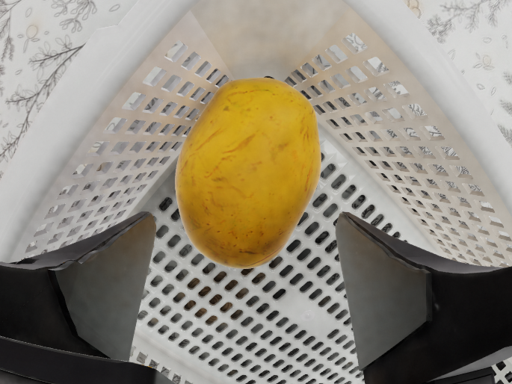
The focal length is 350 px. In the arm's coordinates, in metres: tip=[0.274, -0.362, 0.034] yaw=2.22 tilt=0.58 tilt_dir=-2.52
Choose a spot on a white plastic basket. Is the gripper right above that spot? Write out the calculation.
White plastic basket: at (268, 7)
Going straight down, the gripper lands at: (244, 173)
Offset right in the image ≈ 0.007 m
Offset up in the image ≈ 0.077 m
Image right, in the arm's axes = (cos(yaw), sin(yaw)) = (cos(2.22), sin(2.22)) = (-0.605, 0.797)
Image up, in the arm's axes = (-sin(yaw), cos(yaw)) = (-0.797, -0.605)
Move = offset right × image right + offset up × image up = 0.007 × (-0.605, 0.797) + 0.077 × (-0.797, -0.605) = (-0.066, -0.041) m
New position = tip + move = (0.274, -0.362) + (-0.066, -0.041) = (0.208, -0.403) m
Length of the move = √((-0.066)² + (-0.041)²) = 0.078 m
Lined up (within 0.02 m)? 0.078 ≥ 0.02, so no
